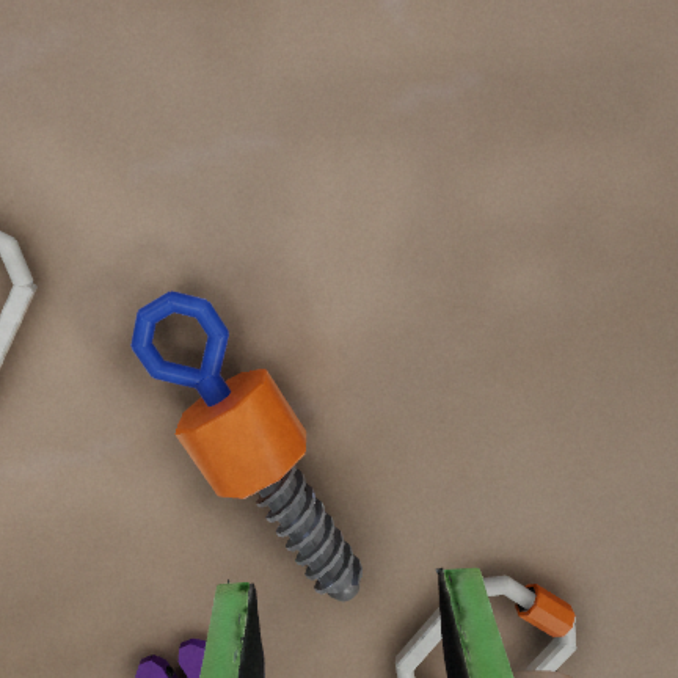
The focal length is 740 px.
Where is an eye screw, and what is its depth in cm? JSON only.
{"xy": [228, 430], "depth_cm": 17.5}
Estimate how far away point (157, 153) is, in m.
0.182
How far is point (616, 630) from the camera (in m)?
0.218
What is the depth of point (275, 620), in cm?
22.2
